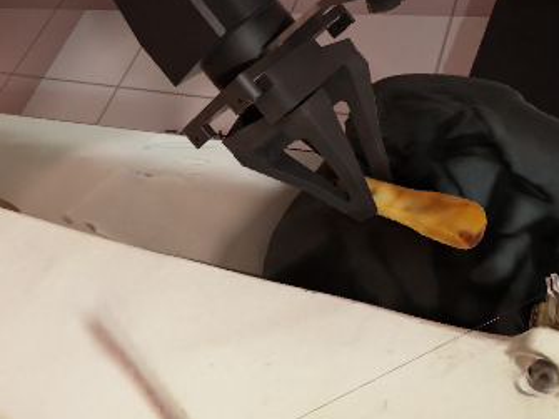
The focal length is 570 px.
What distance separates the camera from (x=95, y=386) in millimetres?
191

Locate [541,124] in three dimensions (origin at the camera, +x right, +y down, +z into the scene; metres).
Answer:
(0.189, -0.062, 0.409)

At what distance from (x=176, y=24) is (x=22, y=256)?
12.9 centimetres

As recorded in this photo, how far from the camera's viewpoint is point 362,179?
30.2 centimetres

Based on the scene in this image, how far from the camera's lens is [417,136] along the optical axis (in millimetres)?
382

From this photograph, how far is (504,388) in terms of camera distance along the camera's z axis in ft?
0.509

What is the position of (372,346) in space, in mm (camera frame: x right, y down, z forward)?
(27, 39, 171)

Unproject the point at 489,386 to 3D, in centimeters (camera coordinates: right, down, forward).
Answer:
(5.5, 4.6, 15.6)

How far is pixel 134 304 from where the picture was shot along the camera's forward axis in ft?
0.658

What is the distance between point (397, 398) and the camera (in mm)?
161

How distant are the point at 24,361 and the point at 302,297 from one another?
0.100m

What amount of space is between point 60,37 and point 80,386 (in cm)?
193.3

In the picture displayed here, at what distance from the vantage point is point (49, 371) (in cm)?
19.9

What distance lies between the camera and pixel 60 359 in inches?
7.84

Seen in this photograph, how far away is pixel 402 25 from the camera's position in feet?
4.818

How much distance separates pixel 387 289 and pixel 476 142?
0.426ft

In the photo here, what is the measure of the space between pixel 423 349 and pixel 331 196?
0.515 ft

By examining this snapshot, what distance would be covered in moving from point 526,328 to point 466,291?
38mm
